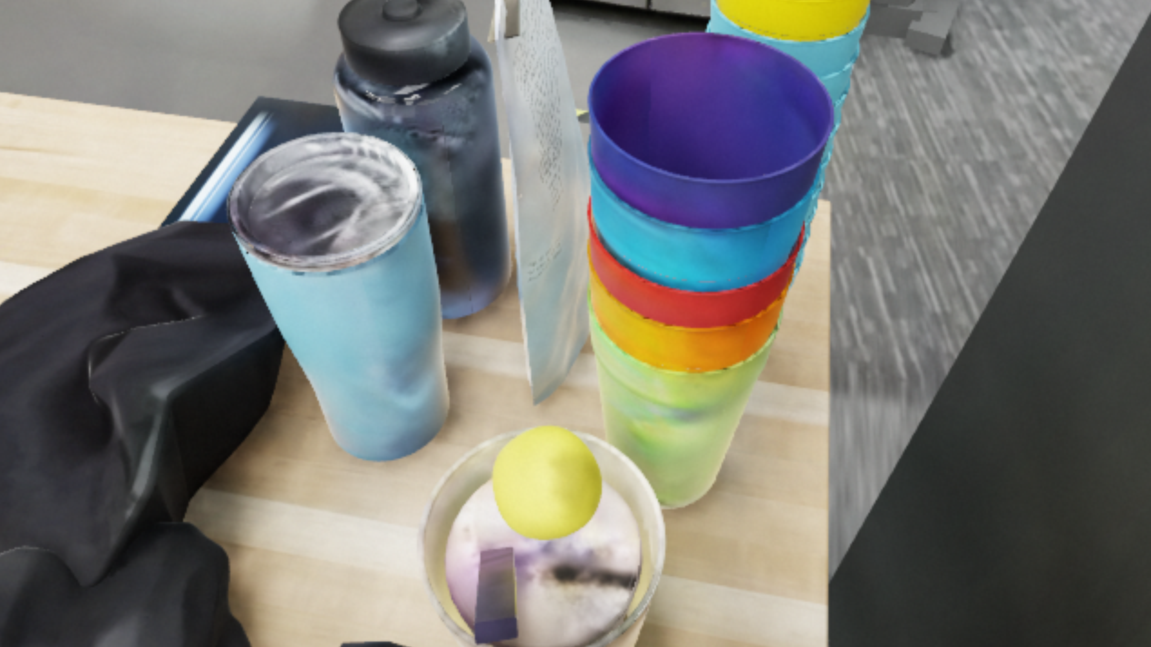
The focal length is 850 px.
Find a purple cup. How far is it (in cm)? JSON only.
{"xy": [709, 96], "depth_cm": 35.7}
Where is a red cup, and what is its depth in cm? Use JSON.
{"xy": [718, 314], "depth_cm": 32.9}
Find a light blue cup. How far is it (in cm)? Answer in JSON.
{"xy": [725, 247], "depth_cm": 30.2}
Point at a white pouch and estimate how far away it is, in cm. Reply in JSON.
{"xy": [537, 136], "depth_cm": 39.3}
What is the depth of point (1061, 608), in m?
0.748
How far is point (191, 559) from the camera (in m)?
0.385
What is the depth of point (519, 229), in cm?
40.2
